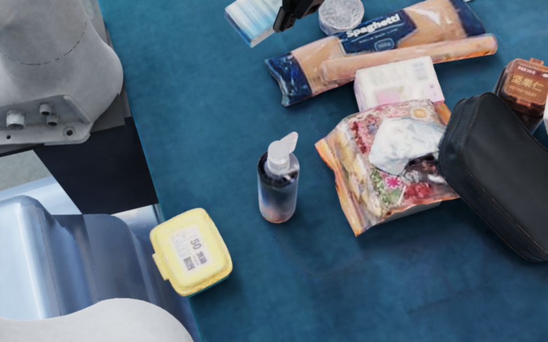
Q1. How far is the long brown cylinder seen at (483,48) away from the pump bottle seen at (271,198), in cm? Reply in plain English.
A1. Roughly 36.4 cm in a straight line.

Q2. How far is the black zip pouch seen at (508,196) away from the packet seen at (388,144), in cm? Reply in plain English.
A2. Roughly 15.0 cm in a straight line.

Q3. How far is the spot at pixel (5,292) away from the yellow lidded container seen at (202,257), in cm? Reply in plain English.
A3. Roughly 23.5 cm in a straight line.

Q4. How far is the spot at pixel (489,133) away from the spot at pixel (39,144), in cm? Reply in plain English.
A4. Roughly 55.8 cm in a straight line.

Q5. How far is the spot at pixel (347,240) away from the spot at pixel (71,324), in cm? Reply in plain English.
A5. Roughly 48.5 cm in a straight line.

